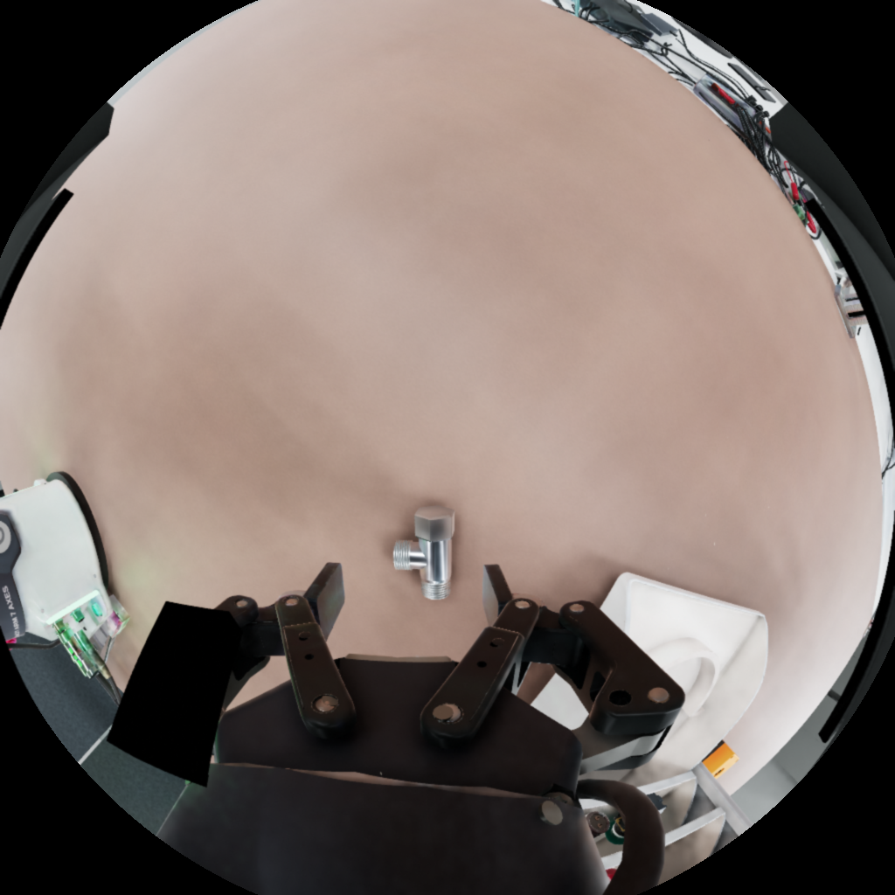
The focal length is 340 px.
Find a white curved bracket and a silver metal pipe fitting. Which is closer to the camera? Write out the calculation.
White curved bracket: at (697, 696), depth ≈ 21.1 cm
Silver metal pipe fitting: at (435, 540), depth ≈ 19.1 cm
Compare the depths: 19.1 < 21.1
Closer to the camera: silver metal pipe fitting
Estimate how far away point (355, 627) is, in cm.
21.9
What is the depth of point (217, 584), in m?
0.211
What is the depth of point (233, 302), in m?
0.194
